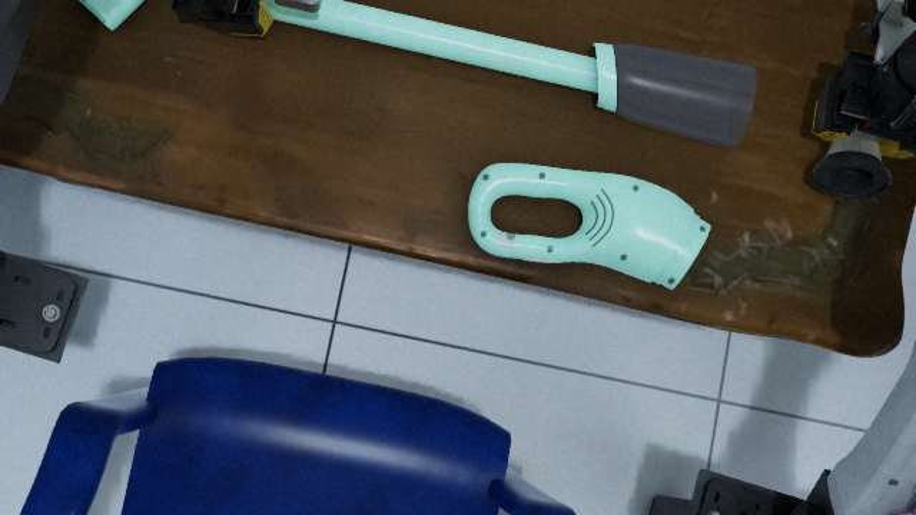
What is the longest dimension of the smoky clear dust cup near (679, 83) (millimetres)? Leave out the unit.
145

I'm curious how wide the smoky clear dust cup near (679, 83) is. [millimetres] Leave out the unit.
74

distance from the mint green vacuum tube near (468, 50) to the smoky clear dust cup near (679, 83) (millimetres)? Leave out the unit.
197

